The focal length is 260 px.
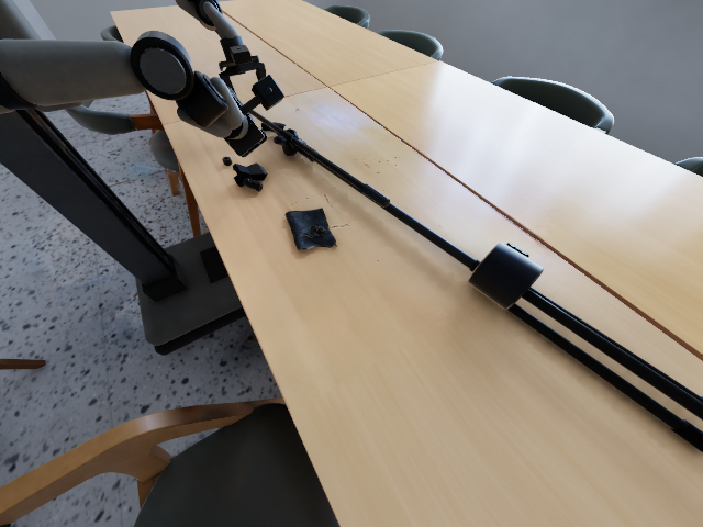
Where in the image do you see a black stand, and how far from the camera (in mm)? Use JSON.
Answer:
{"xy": [494, 272], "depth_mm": 420}

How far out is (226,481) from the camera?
1.844 feet

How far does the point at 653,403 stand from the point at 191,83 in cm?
76.3

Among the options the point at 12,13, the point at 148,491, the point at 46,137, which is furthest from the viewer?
the point at 46,137

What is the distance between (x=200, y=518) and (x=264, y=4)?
104.58 inches

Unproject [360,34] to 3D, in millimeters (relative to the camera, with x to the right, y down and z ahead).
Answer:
(52, -1267, 1447)

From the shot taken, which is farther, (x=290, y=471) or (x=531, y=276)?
(x=290, y=471)

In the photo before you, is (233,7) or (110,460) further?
(233,7)

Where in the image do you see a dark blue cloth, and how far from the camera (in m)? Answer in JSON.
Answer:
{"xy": [305, 220], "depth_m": 0.583}

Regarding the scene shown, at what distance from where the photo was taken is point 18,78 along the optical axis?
27.8cm

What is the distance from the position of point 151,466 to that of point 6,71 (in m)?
0.672

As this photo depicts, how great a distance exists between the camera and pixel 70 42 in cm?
29.0

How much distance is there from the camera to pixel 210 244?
49.93 inches

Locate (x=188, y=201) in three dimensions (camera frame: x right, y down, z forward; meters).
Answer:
(-0.816, -0.310, 1.308)

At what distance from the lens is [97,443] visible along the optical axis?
397 millimetres

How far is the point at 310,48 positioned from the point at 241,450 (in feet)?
5.372

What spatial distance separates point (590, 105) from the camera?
1080 mm

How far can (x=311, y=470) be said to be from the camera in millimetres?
571

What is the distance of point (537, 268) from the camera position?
0.407 m

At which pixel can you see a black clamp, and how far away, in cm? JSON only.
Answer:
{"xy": [250, 176], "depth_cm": 66.3}
